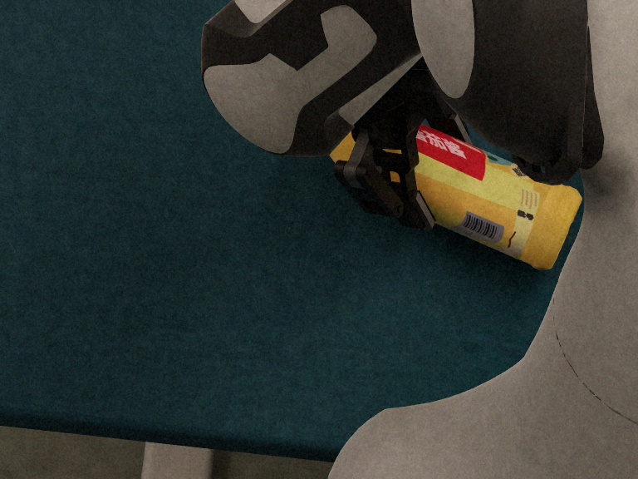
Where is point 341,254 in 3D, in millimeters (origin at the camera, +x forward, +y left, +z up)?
(1469, -16, -10)

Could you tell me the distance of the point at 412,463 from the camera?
3.255 feet

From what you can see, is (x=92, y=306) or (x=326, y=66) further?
(x=92, y=306)

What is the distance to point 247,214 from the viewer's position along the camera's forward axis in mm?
1476

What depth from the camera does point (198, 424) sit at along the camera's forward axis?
1.407m

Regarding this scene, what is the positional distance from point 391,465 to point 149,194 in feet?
1.706

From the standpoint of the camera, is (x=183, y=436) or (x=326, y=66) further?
(x=183, y=436)

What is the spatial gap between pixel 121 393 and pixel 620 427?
23.83 inches

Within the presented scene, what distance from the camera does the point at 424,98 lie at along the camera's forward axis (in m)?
1.288

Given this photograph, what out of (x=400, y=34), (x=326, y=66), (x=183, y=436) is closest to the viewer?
(x=400, y=34)

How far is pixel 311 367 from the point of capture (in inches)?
56.34

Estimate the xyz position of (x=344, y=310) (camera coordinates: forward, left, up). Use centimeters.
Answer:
(145.1, -1.7, -4.9)

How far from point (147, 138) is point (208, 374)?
7.20 inches

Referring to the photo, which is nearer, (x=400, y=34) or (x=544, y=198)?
(x=400, y=34)

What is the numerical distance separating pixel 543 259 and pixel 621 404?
0.575 metres

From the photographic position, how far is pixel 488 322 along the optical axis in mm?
1457

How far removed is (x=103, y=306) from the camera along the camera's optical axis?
1.437m

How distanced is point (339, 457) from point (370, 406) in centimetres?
38.9

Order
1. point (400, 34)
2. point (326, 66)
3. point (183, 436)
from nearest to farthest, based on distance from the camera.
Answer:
1. point (400, 34)
2. point (326, 66)
3. point (183, 436)

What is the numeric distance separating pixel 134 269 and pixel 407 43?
19.07 inches

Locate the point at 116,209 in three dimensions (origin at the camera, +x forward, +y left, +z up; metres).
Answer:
(1.469, 0.140, 0.020)

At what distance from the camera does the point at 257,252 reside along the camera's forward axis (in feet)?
4.804

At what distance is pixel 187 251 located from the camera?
1460 millimetres
